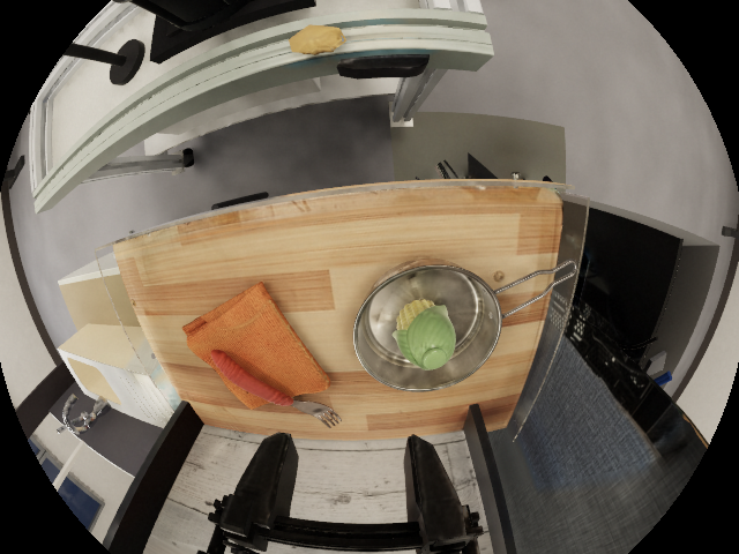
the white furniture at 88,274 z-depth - 10.2 inches
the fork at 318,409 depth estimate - 8.7 inches
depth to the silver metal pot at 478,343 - 6.8 inches
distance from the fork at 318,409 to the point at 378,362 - 3.7 inches
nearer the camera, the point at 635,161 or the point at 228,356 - the point at 228,356
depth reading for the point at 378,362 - 7.1 inches
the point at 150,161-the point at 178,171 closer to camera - the point at 150,161
